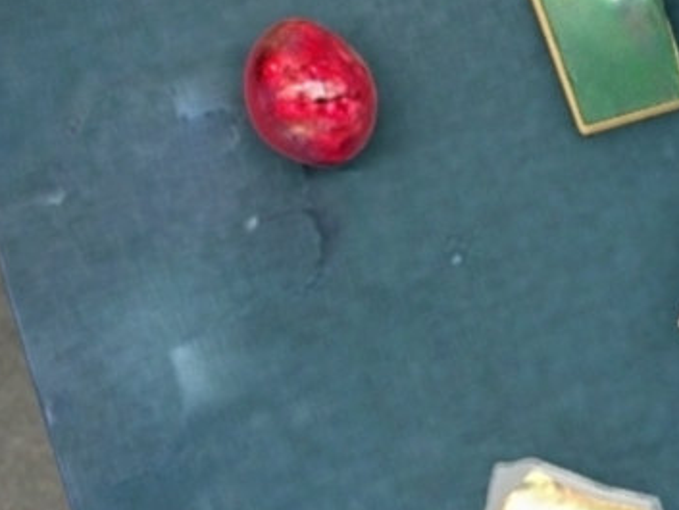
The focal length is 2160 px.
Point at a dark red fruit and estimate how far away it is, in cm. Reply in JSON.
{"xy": [327, 89], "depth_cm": 122.1}
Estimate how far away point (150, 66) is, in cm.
128.6
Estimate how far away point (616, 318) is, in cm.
129.8
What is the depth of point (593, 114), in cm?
128.7
